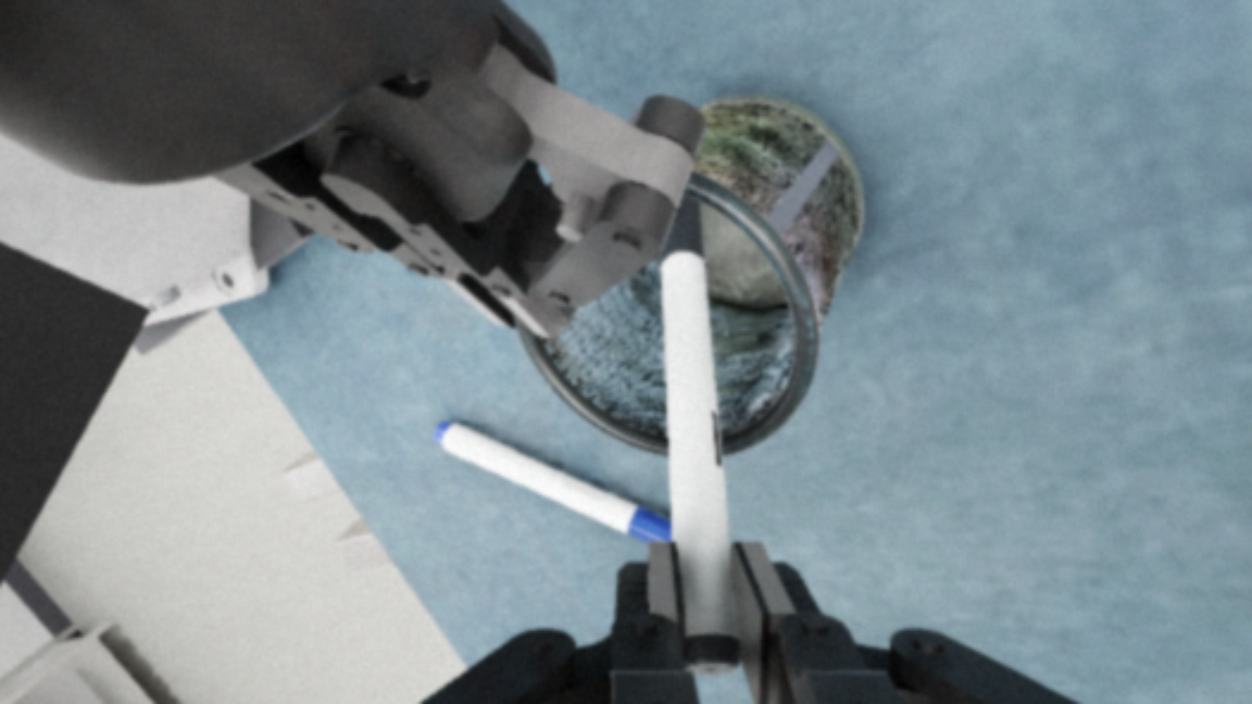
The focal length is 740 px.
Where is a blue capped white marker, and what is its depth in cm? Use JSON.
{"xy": [472, 445], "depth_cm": 38.9}
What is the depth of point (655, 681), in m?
0.11
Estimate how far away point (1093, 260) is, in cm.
23.8
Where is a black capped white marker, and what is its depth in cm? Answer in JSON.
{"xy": [708, 524], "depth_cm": 17.5}
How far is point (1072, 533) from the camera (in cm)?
28.4
